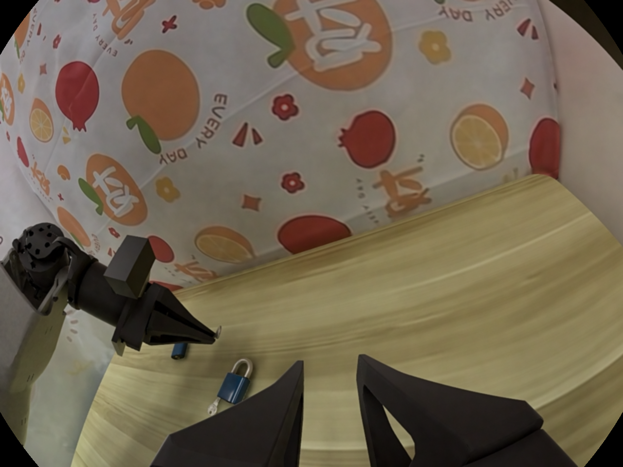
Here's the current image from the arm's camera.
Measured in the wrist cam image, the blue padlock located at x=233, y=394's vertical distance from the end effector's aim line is 122 mm down.
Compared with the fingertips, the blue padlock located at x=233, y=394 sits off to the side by 91 mm to the left.
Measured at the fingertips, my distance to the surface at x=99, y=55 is 410 mm.
